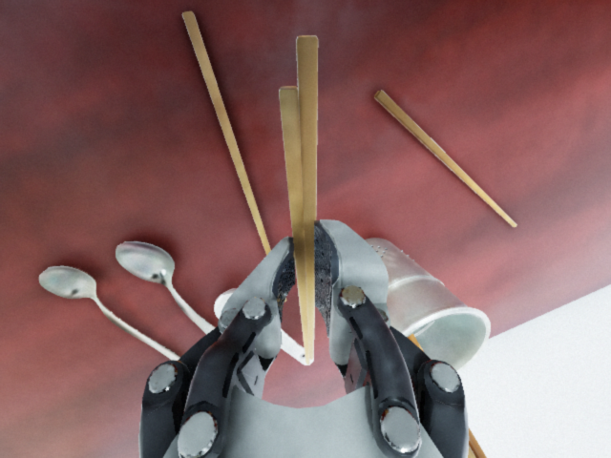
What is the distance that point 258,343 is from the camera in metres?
0.087

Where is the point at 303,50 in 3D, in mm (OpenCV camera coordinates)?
(-1, -52, 69)

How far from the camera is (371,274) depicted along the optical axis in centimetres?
8.2

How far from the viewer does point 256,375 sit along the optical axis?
79mm

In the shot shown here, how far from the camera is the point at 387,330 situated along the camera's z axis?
6.6cm

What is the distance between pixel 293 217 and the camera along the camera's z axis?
0.111 metres

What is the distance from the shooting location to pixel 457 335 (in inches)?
7.61

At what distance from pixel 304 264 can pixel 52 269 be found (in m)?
0.205

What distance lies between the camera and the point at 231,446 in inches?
2.11

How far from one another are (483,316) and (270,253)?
14.9 cm

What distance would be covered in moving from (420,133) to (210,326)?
272 mm

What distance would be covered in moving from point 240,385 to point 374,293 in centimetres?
5.2

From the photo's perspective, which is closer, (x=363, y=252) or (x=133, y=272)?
(x=363, y=252)

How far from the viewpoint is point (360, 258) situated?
0.083m

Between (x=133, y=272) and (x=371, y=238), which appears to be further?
(x=371, y=238)

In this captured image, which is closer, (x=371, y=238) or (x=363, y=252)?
(x=363, y=252)

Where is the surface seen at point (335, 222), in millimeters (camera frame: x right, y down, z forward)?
(12, -2, 96)
